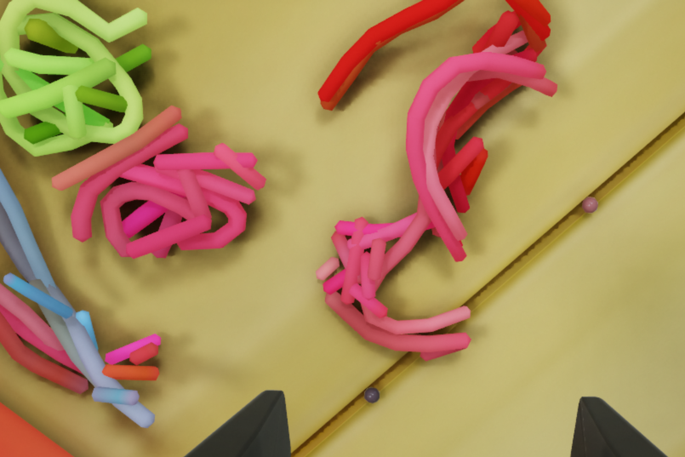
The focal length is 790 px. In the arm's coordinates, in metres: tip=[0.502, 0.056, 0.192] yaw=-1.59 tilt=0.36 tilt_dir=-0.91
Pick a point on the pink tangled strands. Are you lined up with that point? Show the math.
Pink tangled strands: pixel (188, 197)
Going straight down, the gripper lands at: (305, 205)
Gap right in the picture ≈ -0.035 m
Gap up in the picture ≈ 0.007 m
Picture right, in the arm's axes = (cos(yaw), sin(yaw)) = (cos(-1.59), sin(-1.59)) = (-0.019, -1.000)
Picture up, in the arm's axes = (-sin(yaw), cos(yaw)) = (1.000, -0.019)
Move = gap right × picture right + gap up × picture up = -0.035 × (-0.019, -1.000) + 0.007 × (1.000, -0.019) = (0.008, 0.035) m
Goal = tip + move = (0.502, 0.056) + (0.008, 0.035) = (0.510, 0.091) m
Length of the move = √(0.008² + 0.035²) = 0.036 m
Lined up (within 0.02 m)? 0.036 ≥ 0.02, so no
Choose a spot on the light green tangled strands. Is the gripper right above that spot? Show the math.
Light green tangled strands: pixel (95, 70)
Going straight down, the gripper lands at: (305, 205)
Gap right in the picture ≈ -0.055 m
Gap up in the picture ≈ 0.042 m
Picture right, in the arm's axes = (cos(yaw), sin(yaw)) = (cos(-1.59), sin(-1.59)) = (-0.019, -1.000)
Picture up, in the arm's axes = (-sin(yaw), cos(yaw)) = (1.000, -0.019)
Move = gap right × picture right + gap up × picture up = -0.055 × (-0.019, -1.000) + 0.042 × (1.000, -0.019) = (0.043, 0.054) m
Goal = tip + move = (0.502, 0.056) + (0.043, 0.054) = (0.545, 0.110) m
Length of the move = √(0.043² + 0.054²) = 0.069 m
Lined up (within 0.02 m)? 0.069 ≥ 0.02, so no
